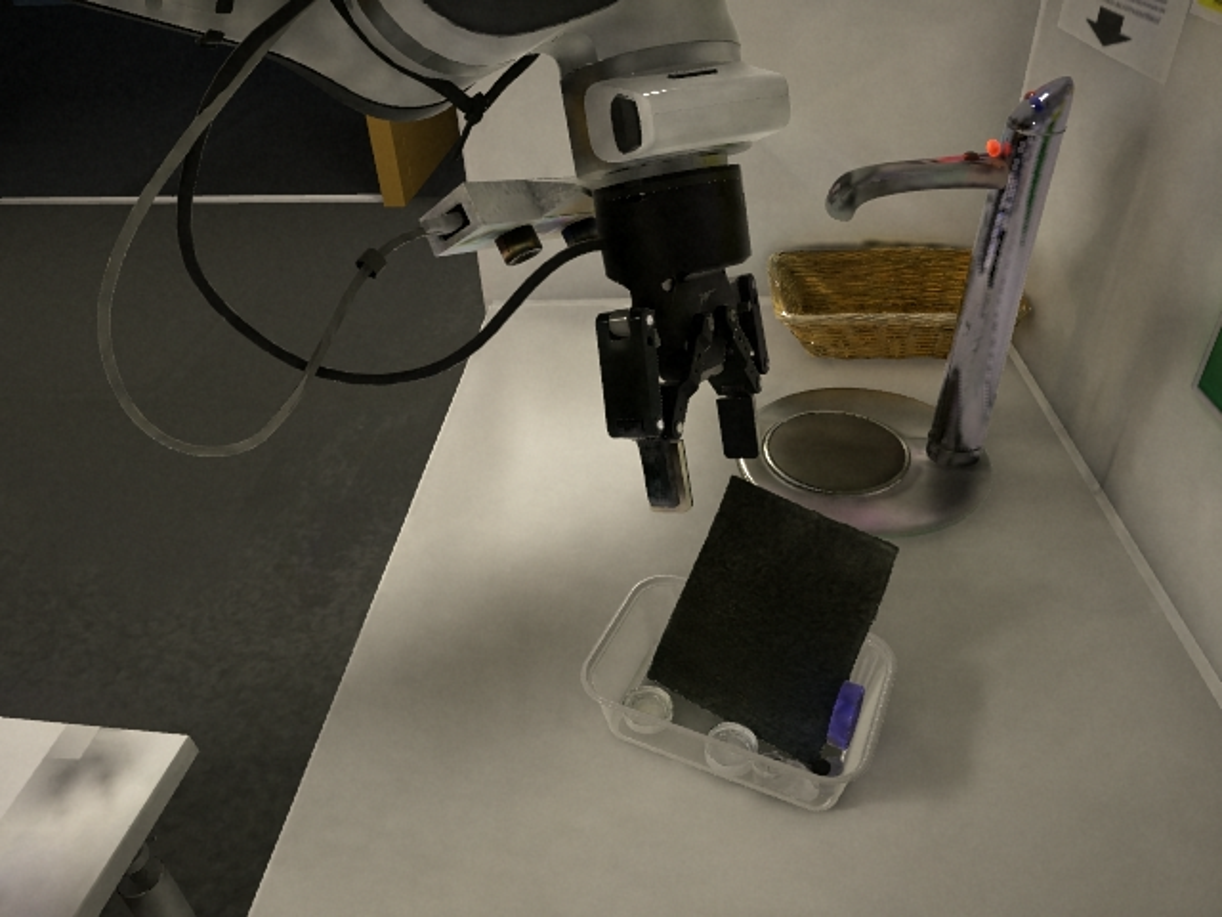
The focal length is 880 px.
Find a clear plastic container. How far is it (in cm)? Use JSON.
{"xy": [648, 621], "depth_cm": 59.9}
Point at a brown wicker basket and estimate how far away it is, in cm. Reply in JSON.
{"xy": [808, 291], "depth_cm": 100.9}
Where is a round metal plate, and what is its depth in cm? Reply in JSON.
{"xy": [867, 465], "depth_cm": 75.6}
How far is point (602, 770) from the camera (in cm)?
53.6
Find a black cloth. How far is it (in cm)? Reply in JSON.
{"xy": [787, 591], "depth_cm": 55.6}
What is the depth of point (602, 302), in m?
1.05
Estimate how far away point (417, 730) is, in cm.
56.6
